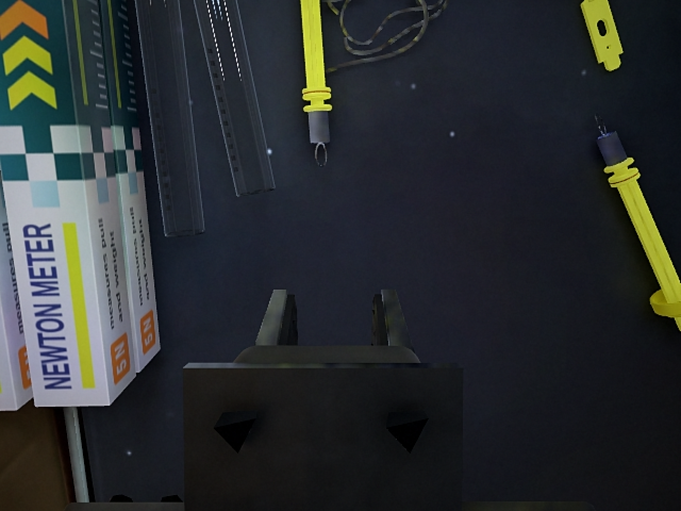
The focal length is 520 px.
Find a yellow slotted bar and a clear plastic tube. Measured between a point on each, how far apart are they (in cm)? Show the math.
Yellow slotted bar: at (595, 7), depth: about 23.8 cm
Clear plastic tube: at (233, 99), depth: about 23.1 cm
Difference across the image: about 17.0 cm
Depth difference = 23.8 - 23.1 = 0.7 cm
Straight-line distance = sqrt(difference across the image^2 + depth difference^2) = sqrt(17.0^2 + 0.7^2) = 17.0 cm
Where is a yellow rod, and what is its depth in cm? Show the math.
Pixel: (660, 258)
Edge pixels: (609, 132), (675, 322)
Apparent span = sqrt((675 - 609)^2 + (322 - 132)^2) = 201 px
Real span: about 9.9 cm
Depth = focal length * real span / apparent span = 520 * 9.9 / 201 = 25.6 cm
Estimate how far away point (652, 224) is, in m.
0.252
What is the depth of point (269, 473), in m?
0.050
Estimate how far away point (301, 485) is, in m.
0.050
